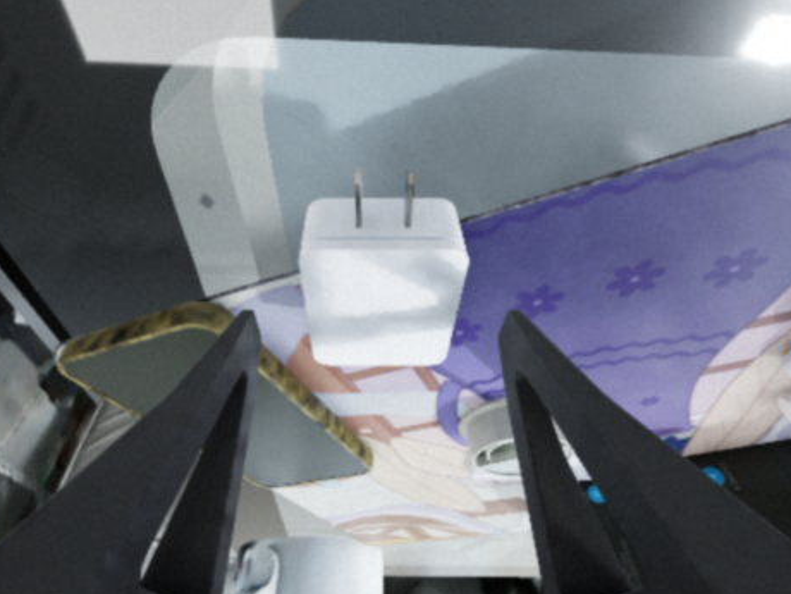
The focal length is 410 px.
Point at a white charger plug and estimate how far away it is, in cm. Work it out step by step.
Position in the image: (384, 286)
Edge pixels: (299, 266), (467, 266)
Span in pixels = 467 − 299 = 168 px
Actual span ≈ 4.4 cm
Depth = focal length × actual span / span in pixels = 410 × 4.4 / 168 = 10.7 cm
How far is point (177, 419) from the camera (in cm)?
7.3
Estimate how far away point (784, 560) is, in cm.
5.1
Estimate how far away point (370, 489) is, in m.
0.291
